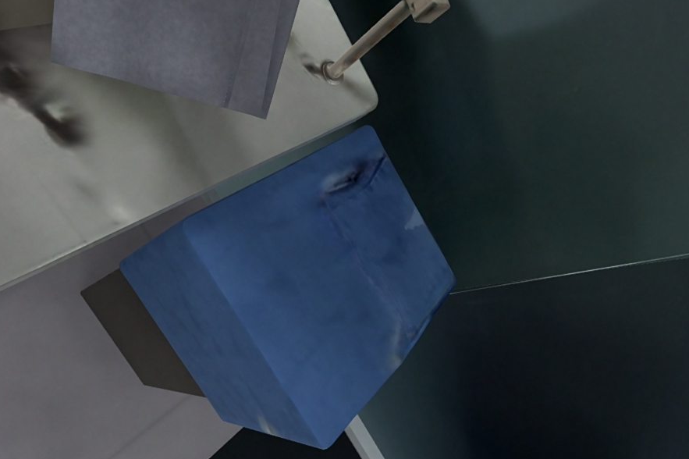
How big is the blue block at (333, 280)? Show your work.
True span ≈ 39.6 cm
Edge pixels: (192, 375), (424, 220)
Span in the image = sqrt((424 - 192)^2 + (375 - 220)^2) = 279 px
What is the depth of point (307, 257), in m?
0.537
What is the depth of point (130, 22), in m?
0.206
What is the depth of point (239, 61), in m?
0.203
